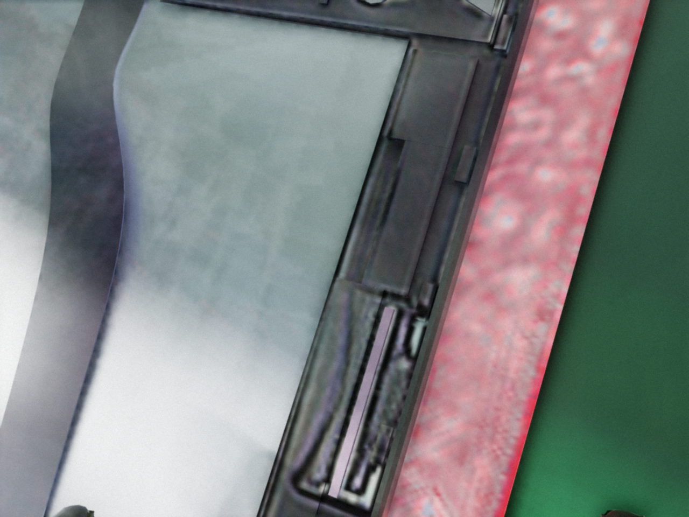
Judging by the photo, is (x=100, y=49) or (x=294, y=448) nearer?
(x=294, y=448)

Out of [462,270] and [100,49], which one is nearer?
[462,270]

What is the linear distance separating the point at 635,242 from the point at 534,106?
2.8 centimetres

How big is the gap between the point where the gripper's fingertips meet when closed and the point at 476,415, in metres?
0.029

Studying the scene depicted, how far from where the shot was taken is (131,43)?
148 millimetres

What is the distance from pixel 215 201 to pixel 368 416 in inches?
1.88

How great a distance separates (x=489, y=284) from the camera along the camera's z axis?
119 millimetres

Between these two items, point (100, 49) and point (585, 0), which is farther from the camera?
point (100, 49)

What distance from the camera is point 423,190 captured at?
0.120 meters

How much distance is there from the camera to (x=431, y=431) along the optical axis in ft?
0.386

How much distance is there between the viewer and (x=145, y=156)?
0.141 metres

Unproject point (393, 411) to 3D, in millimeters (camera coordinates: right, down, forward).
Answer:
(8, 24, 115)

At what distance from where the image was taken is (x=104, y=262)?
0.445 ft

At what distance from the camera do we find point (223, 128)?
0.137 metres

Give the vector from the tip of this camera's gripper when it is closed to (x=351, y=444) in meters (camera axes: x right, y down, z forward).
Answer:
(0.001, -0.009, 0.017)

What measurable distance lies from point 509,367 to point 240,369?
4.5cm

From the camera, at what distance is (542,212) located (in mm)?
119

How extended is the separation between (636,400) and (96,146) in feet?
0.350

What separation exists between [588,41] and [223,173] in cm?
6.7

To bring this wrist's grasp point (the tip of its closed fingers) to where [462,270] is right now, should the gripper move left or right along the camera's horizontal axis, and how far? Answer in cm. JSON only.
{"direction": "right", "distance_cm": 1.9}

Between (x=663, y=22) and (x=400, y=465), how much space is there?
8.6 centimetres

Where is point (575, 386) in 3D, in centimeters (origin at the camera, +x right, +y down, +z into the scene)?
(3.7, 2.0, 11.9)

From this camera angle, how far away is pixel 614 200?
122 millimetres

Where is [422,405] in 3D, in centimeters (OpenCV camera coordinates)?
(1.3, 2.4, 11.9)
